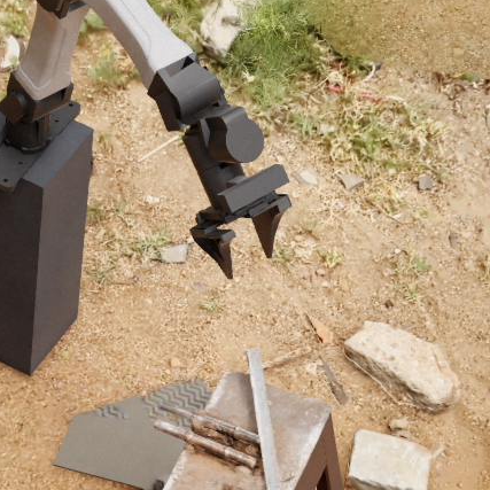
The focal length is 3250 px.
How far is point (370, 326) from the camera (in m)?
4.946
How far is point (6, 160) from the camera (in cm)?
460.0
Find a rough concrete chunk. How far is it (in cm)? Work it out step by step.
Position in the image: (425, 382)
Edge pixels: (362, 328), (446, 402)
Apparent size = √((446 - 362)² + (402 - 328)²) = 112 px
Physical size ≈ 17.5 cm
Depth = focal length × physical size / apparent size = 3250 × 17.5 / 112 = 507.8 cm
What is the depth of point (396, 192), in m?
5.140
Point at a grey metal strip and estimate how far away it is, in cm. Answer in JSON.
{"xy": [254, 357], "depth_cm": 432.7}
